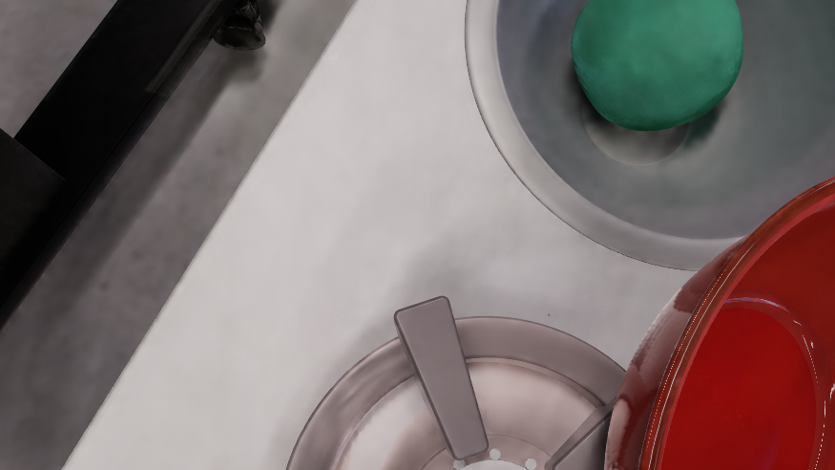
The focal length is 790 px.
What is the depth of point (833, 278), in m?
0.241
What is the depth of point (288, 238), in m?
0.260
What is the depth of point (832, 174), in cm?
29.4
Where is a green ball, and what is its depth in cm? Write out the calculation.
Position in the image: (655, 54)
Edge pixels: (575, 70), (743, 28)
Apparent span = √((743 - 575)² + (70 - 28)²) = 173 px
Actual span ≈ 6.3 cm
Depth = focal length × actual span / apparent span = 790 × 6.3 / 173 = 28.8 cm
